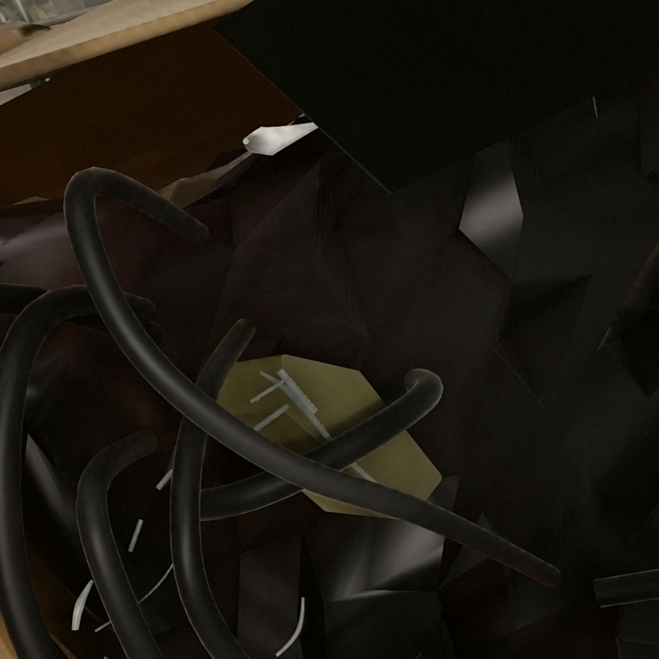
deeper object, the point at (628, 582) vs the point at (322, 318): The point at (322, 318).
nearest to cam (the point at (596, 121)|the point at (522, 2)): The point at (522, 2).
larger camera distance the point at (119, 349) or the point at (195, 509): The point at (119, 349).
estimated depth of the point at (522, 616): 0.262 m.
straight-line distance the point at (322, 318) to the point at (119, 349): 0.055 m.
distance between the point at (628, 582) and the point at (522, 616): 0.072 m.
